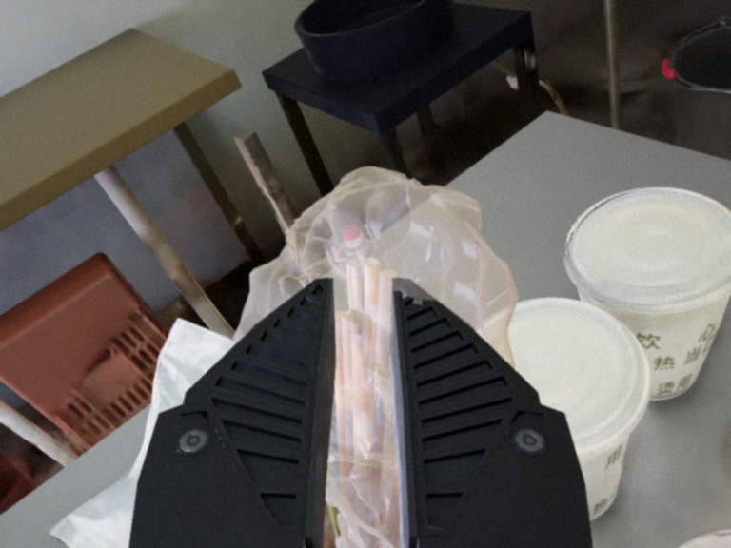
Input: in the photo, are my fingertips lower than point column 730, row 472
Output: no
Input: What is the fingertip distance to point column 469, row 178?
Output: ~42.0 centimetres
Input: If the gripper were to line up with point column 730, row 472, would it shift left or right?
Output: right
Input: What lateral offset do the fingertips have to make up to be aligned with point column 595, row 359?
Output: 9.8 centimetres right
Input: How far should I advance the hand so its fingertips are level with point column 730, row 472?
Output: ~7.1 centimetres
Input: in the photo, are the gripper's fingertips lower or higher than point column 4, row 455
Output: higher
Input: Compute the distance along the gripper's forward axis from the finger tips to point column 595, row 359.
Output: ~6.8 centimetres
